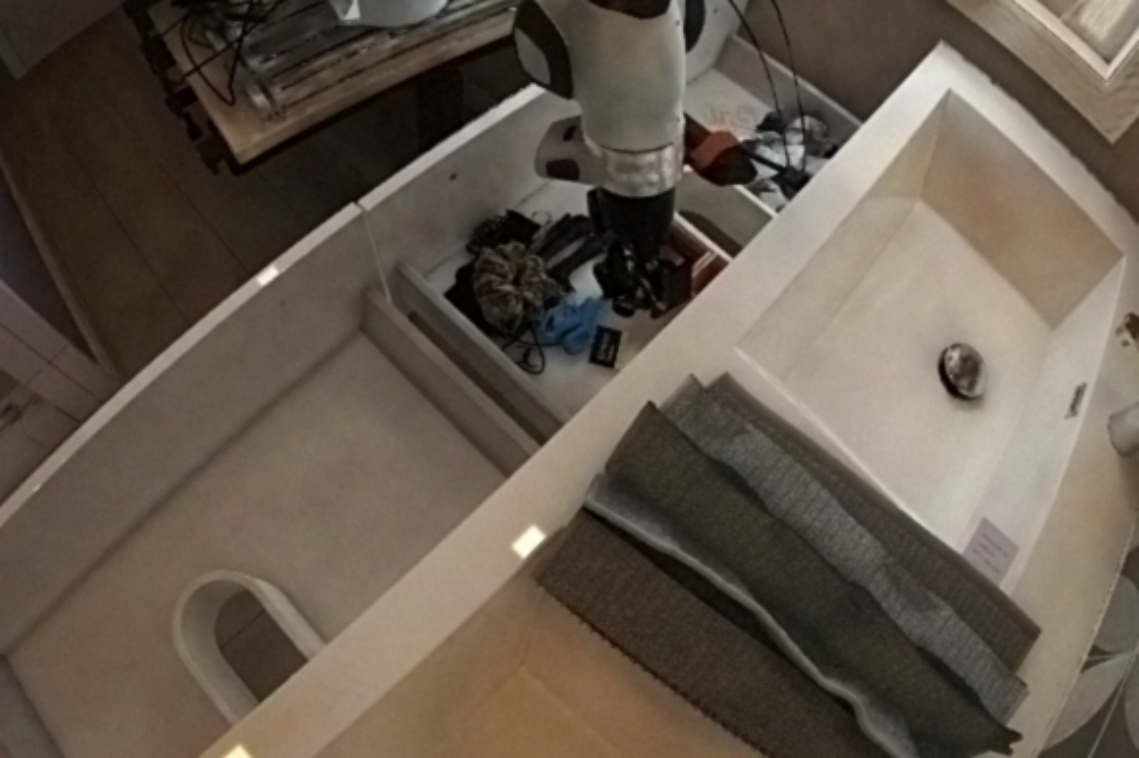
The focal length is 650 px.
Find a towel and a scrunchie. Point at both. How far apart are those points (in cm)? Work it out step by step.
Towel: at (739, 495), depth ~ 37.6 cm
Scrunchie: at (501, 270), depth ~ 74.0 cm
Difference in the image plane ~ 24.5 cm
Depth difference = 74.0 - 37.6 = 36.4 cm
Straight-line distance = sqrt(difference in the image plane**2 + depth difference**2) = sqrt(24.5**2 + 36.4**2) = 43.9 cm
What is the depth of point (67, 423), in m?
1.31
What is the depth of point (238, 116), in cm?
77.7
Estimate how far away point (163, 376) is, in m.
0.55
